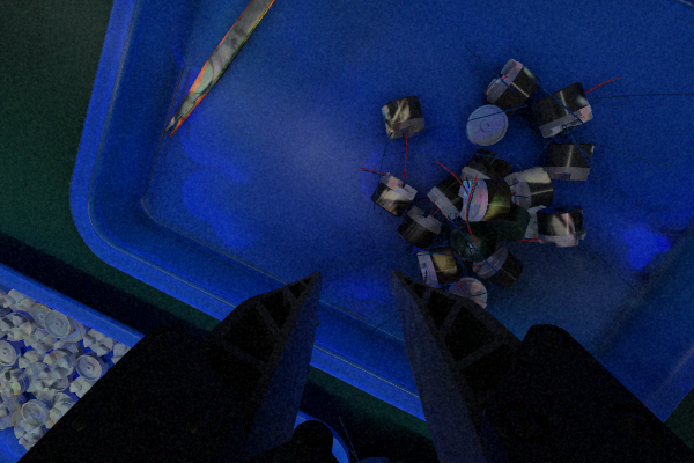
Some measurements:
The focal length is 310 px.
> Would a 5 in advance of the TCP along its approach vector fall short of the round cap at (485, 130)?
No
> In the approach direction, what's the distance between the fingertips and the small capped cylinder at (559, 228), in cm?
About 2.7 cm
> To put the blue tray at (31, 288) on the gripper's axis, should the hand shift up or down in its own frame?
Down
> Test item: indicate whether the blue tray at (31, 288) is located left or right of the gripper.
Left
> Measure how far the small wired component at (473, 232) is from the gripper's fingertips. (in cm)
About 6.5 cm
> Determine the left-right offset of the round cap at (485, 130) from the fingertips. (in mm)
Right: 66 mm
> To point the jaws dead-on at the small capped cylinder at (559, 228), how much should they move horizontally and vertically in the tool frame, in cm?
Right: 9.6 cm / up: 1.7 cm
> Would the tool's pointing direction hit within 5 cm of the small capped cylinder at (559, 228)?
No
